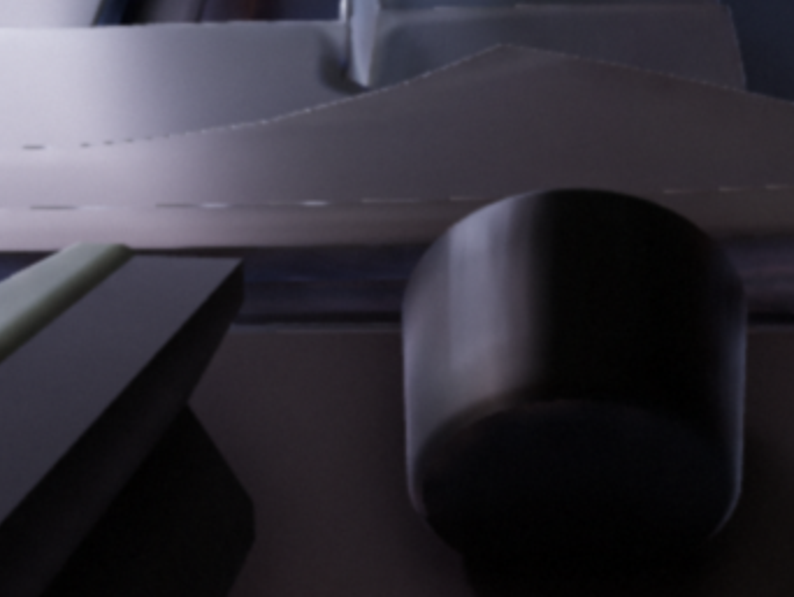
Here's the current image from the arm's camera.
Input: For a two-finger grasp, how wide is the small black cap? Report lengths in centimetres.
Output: 2.6
